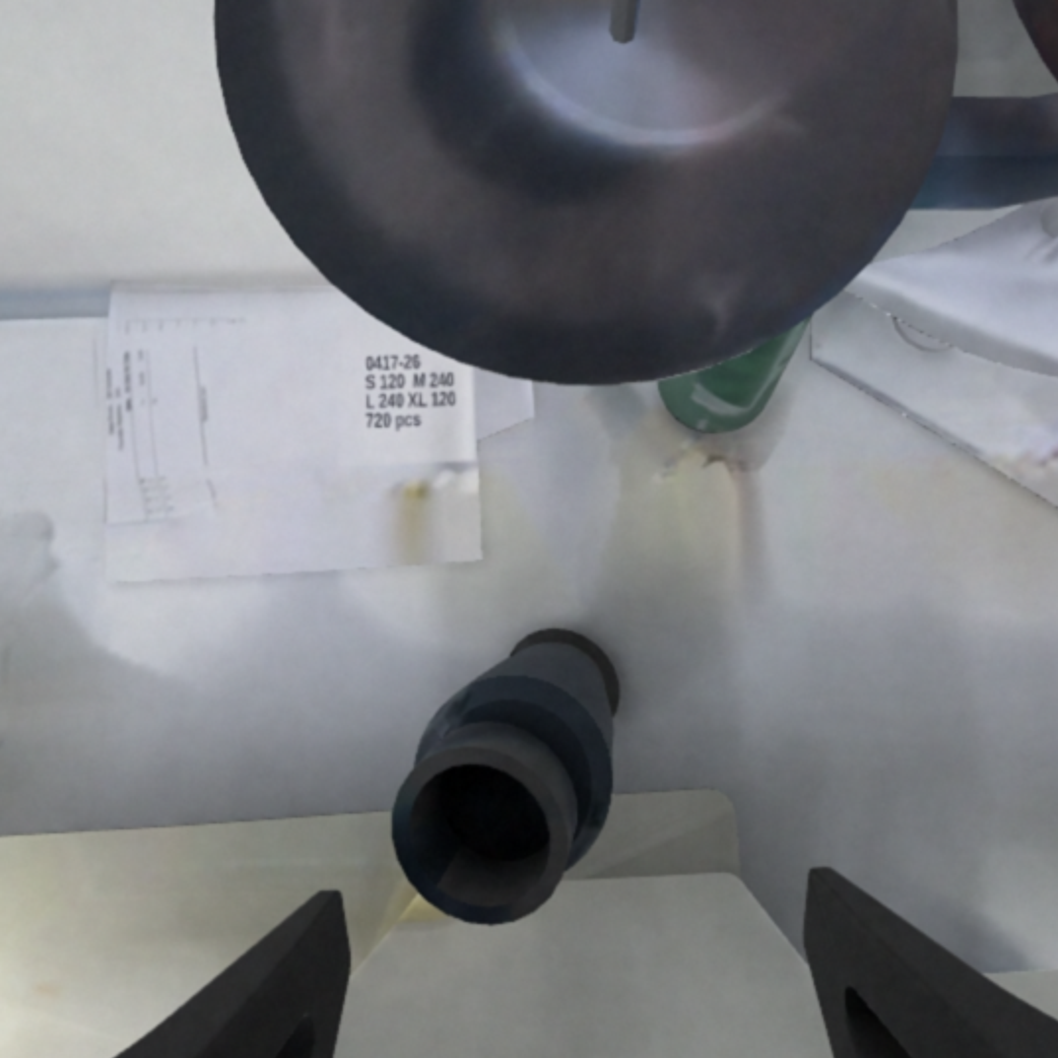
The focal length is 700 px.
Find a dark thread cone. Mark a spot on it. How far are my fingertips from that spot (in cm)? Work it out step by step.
Where the fingertips would meet: at (578, 912), depth ~ 10.2 cm
Dark thread cone: at (554, 702), depth ~ 12.8 cm
Forward = object depth - fingertip depth = 12.8 - 10.2 = 2.6 cm
Right of the fingertips ~ -0.5 cm
Down from the fingertips ~ -2.5 cm
Straight-line distance = sqrt(forward**2 + right**2 + down**2) = sqrt(2.6**2 + (-0.5)**2 + (-2.5)**2) = 3.6 cm
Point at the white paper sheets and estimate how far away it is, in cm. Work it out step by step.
Location: (331, 450)
Edges: (106, 431), (494, 434)
Apparent size = sqrt((494 - 106)**2 + (434 - 431)**2) = 388 px
Real size ~ 17.2 cm
Distance = focal length * real size / apparent size = 700 * 17.2 / 388 = 31.0 cm
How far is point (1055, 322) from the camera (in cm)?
26.1
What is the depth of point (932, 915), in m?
0.294
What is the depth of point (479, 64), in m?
0.123
